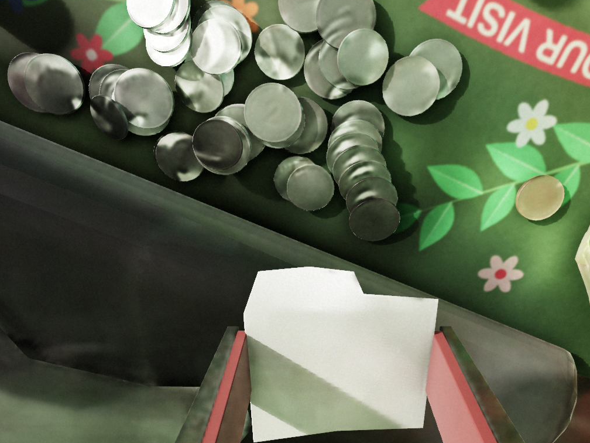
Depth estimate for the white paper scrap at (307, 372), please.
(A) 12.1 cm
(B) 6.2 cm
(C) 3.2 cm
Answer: A
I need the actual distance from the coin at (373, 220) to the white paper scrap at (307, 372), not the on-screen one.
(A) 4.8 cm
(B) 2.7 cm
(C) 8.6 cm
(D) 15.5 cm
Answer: C
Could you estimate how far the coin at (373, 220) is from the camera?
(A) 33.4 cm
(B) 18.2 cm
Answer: B
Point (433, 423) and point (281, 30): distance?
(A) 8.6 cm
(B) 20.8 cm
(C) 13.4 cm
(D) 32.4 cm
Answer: B
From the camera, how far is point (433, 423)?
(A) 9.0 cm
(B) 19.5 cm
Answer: B
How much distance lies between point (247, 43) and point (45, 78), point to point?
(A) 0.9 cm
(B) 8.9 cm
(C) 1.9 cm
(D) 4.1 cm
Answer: B
